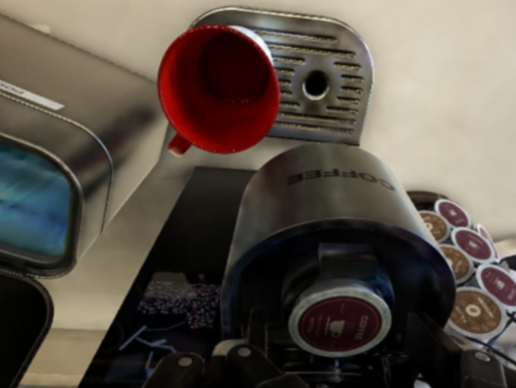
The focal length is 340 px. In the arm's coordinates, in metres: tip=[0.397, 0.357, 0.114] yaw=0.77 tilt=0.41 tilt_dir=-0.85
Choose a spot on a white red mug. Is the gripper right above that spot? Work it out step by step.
White red mug: at (223, 115)
Where the gripper would land: (324, 266)
Gap right in the image ~ -0.085 m
Gap up in the image ~ 0.034 m
Image right, in the arm's axes = (cos(yaw), sin(yaw)) = (cos(0.77), sin(0.77)) = (0.718, 0.696)
Image up, in the arm's axes = (-sin(yaw), cos(yaw)) = (-0.696, 0.718)
Move = gap right * image right + gap up * image up = -0.085 * (0.718, 0.696) + 0.034 * (-0.696, 0.718) = (-0.085, -0.035) m
Target = tip + move = (0.397, 0.357) + (-0.085, -0.035) = (0.312, 0.322) m
Length of the move = sqrt((-0.085)**2 + (-0.035)**2) = 0.092 m
Lined up (within 0.02 m)? 0.092 >= 0.02, so no
